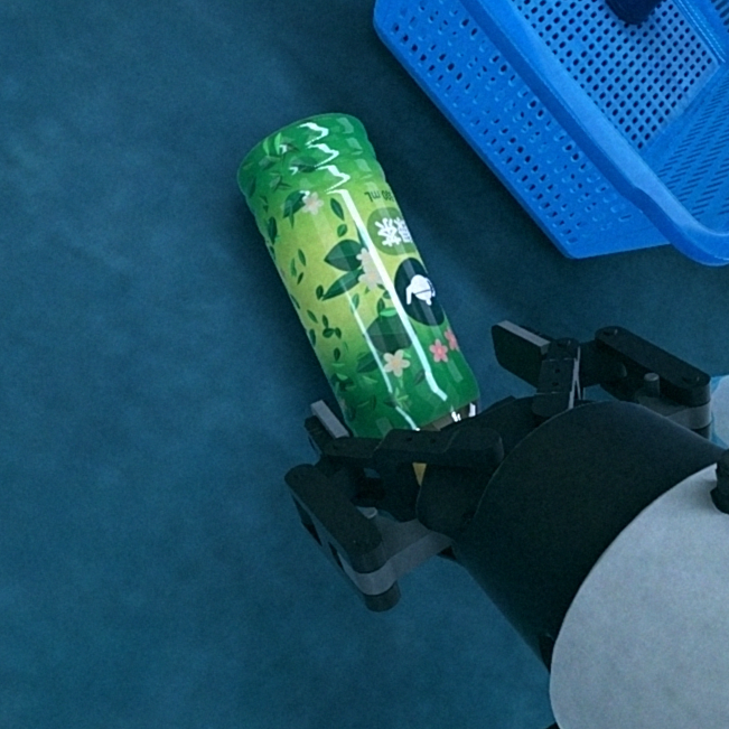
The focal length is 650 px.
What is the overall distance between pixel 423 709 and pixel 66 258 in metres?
0.28

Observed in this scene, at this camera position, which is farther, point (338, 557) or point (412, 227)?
point (412, 227)

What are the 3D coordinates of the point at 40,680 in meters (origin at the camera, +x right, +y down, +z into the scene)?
(-0.129, 0.126, 0.255)

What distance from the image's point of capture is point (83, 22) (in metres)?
0.33

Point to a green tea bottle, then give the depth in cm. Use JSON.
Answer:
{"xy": [363, 318], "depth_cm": 28.4}

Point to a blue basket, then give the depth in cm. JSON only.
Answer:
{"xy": [719, 134], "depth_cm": 43.6}

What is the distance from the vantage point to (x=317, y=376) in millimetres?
333

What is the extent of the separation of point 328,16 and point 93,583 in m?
0.33

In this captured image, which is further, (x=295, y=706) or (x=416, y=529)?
(x=295, y=706)

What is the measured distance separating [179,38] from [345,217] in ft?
0.49

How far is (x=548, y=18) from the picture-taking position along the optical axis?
18.08 inches

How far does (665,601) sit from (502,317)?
0.931 feet

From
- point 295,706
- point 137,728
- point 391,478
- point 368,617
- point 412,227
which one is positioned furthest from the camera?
point 412,227

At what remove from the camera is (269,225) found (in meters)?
0.30

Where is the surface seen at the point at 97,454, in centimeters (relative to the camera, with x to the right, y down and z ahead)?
(-11.6, 3.9, 28.3)

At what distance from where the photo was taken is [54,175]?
0.30 meters

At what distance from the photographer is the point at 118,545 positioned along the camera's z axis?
0.28m

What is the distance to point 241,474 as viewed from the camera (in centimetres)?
30.6

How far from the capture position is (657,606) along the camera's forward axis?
0.12 metres
